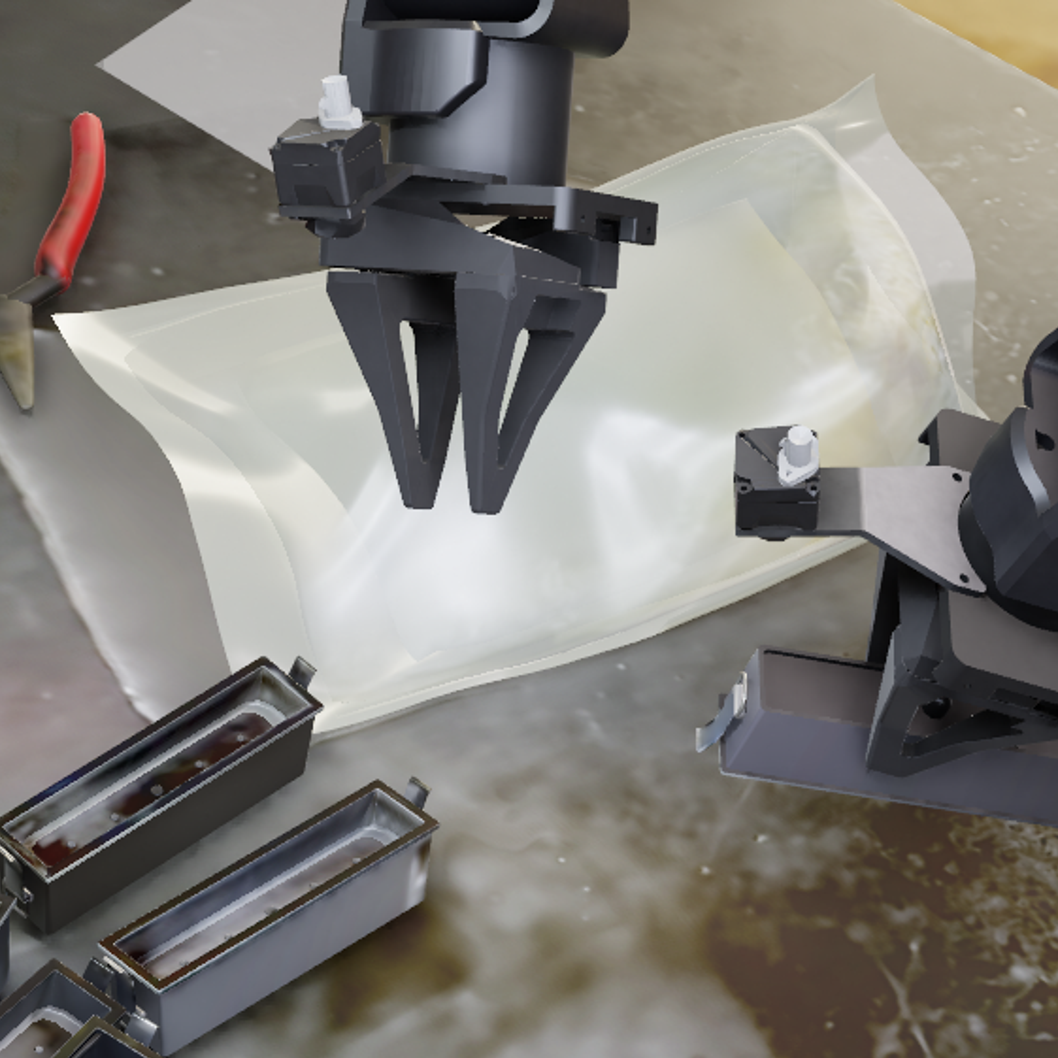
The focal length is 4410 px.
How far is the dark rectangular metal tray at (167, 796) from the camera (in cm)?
160.0
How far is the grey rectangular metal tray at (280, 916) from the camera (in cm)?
150.4
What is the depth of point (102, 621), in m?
1.62
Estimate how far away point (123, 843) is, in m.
1.50
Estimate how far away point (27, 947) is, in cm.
151.3
